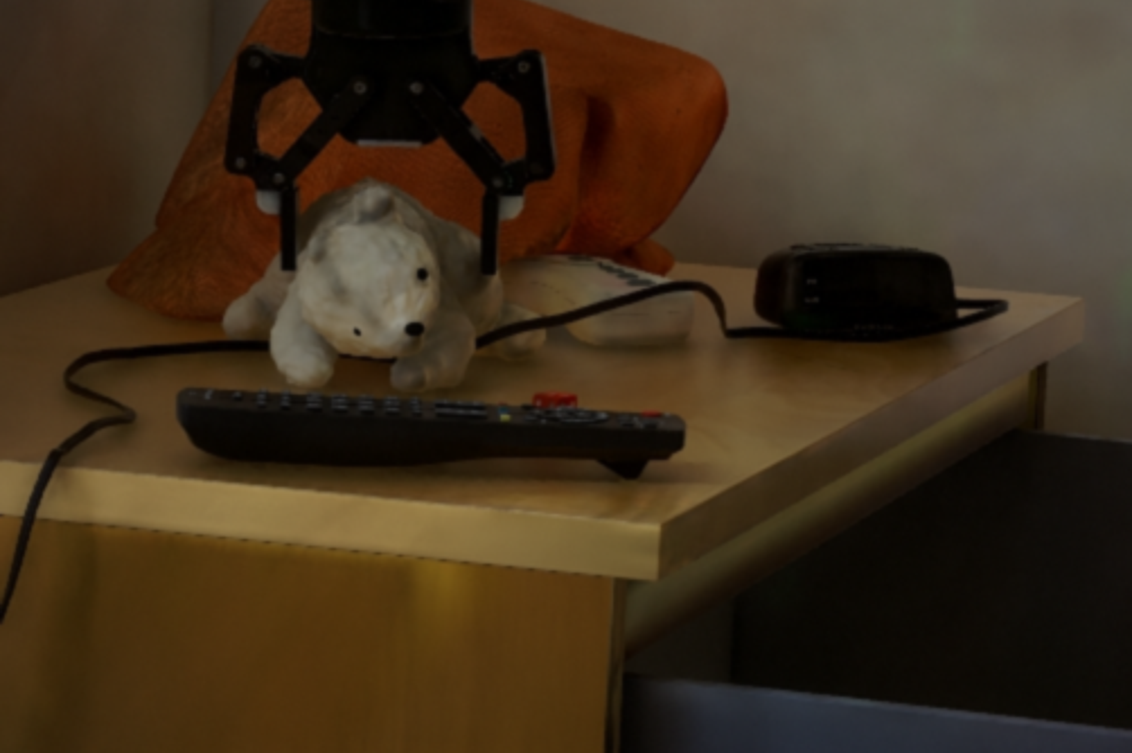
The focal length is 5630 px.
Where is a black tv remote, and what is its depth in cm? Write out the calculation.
Pixel: (341, 427)
Edges: (178, 421), (680, 448)
Apparent size = sqrt((680 - 178)^2 + (448 - 421)^2) = 503 px
Physical size: about 20.8 cm
Depth = focal length * physical size / apparent size = 5630 * 20.8 / 503 = 232.8 cm
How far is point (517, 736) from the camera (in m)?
2.28
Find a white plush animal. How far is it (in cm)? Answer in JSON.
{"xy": [416, 278], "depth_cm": 253.2}
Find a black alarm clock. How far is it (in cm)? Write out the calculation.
Pixel: (797, 296)
Edges: (755, 287), (953, 287)
Apparent size = 953 - 755 = 198 px
Physical size: about 10.2 cm
Depth = focal length * physical size / apparent size = 5630 * 10.2 / 198 = 290.0 cm
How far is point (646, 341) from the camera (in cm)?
275.1
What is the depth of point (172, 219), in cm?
286.0
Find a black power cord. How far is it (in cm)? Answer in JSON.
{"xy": [776, 332], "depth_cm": 280.1}
